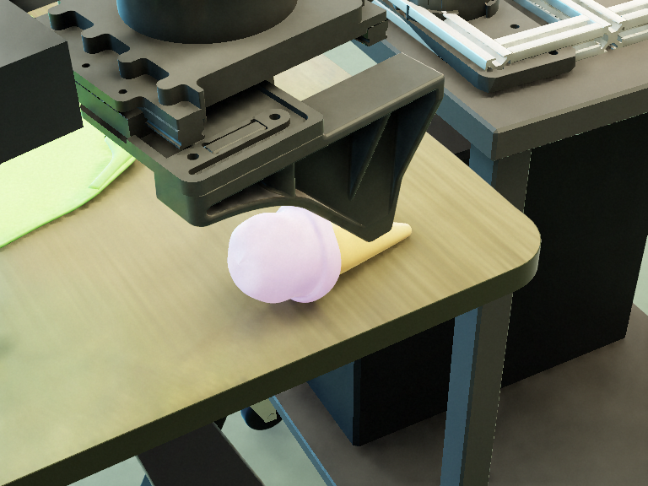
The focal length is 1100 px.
Operator: is the camera less than 50 centimeters away from the point at 352,467
Return a boolean.
Robot: false
Operator: quick q: the point at 340,414 farther from cam than the point at 603,30? Return a boolean.
Robot: true
Operator: I want to know how far the point at 51,94 is from the point at 352,467.
Robot: approx. 89.4 centimeters
Operator: Which is nearer to the camera, would you say: the point at 254,406 or the point at 45,399?
Robot: the point at 45,399
Operator: The point at 608,402 further away than the point at 51,94? Return a boolean.
Robot: true
